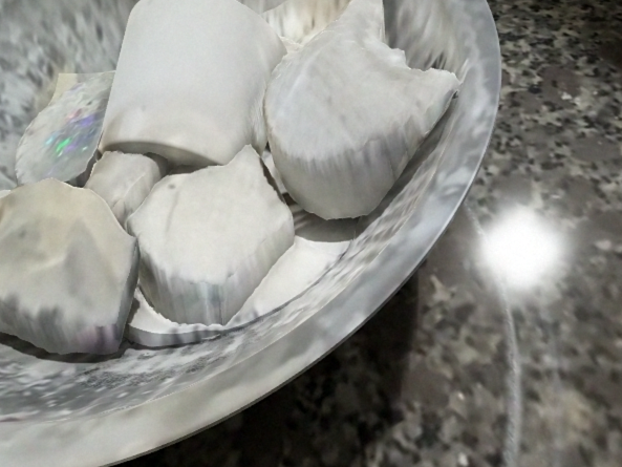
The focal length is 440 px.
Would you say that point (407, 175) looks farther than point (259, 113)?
No

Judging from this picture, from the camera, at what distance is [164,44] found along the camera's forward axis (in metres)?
0.117

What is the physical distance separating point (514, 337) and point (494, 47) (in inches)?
2.91

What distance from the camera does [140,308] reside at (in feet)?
0.364

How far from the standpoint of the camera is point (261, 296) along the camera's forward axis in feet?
0.355

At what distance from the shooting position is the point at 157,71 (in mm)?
114

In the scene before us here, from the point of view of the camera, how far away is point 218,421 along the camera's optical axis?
0.206 ft

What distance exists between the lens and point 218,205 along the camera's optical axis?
10.9 cm

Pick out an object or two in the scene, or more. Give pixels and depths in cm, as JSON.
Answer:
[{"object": "white hollow cylinder", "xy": [175, 102], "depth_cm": 11.2}, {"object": "off-white chunk", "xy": [71, 250], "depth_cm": 10.0}, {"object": "white chunk", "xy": [178, 229], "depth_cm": 10.7}, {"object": "white jagged fragment", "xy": [378, 121], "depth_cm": 9.9}]

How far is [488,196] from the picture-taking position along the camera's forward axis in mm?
140

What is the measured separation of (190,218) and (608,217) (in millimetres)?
121

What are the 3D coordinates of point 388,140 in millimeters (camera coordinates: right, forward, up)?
(18, 98, 21)

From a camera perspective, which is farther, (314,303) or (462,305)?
(462,305)

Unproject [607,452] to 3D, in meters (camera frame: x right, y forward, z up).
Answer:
(0.068, 0.101, -0.050)

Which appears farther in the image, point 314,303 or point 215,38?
point 215,38

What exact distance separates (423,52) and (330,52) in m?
0.029

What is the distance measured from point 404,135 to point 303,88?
0.092ft

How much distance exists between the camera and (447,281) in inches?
5.05
